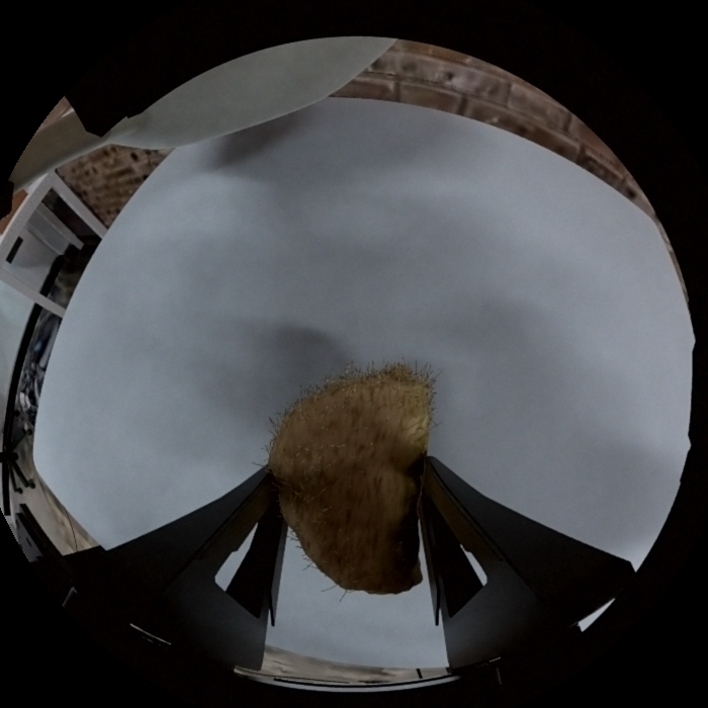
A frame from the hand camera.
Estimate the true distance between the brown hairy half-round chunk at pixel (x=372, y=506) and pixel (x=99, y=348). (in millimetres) 247
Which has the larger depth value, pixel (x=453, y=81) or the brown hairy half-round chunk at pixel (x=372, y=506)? pixel (x=453, y=81)
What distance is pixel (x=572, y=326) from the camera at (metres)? 0.159
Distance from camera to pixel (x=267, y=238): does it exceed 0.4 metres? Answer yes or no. No.
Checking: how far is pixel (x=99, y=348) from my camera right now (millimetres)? 159
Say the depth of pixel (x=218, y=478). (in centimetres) 13.4
